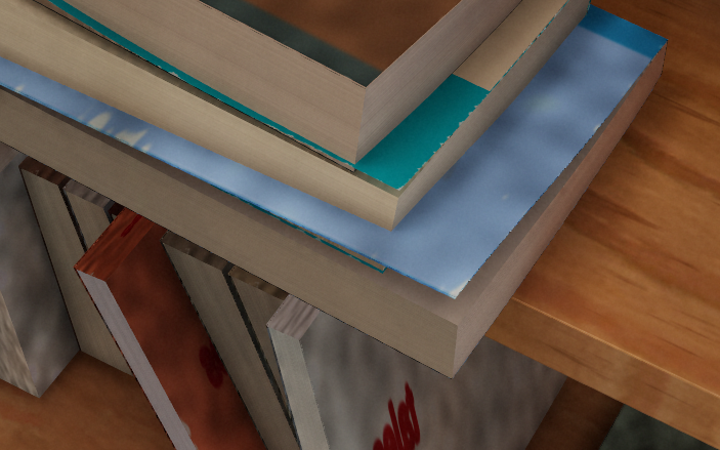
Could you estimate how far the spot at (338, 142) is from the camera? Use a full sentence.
By my estimate, the spot at (338, 142) is 19.6 in from the camera.

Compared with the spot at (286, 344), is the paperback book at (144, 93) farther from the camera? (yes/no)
no

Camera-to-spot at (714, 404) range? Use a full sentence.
The distance between the lens and the spot at (714, 404) is 21.7 in.

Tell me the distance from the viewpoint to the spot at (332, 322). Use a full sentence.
The range from the camera to the spot at (332, 322) is 29.5 in.

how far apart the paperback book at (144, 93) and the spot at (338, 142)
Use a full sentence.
distance from the paperback book at (144, 93) to the spot at (338, 142) is roughly 2.4 in

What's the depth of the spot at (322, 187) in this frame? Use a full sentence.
By my estimate, the spot at (322, 187) is 20.1 in from the camera.

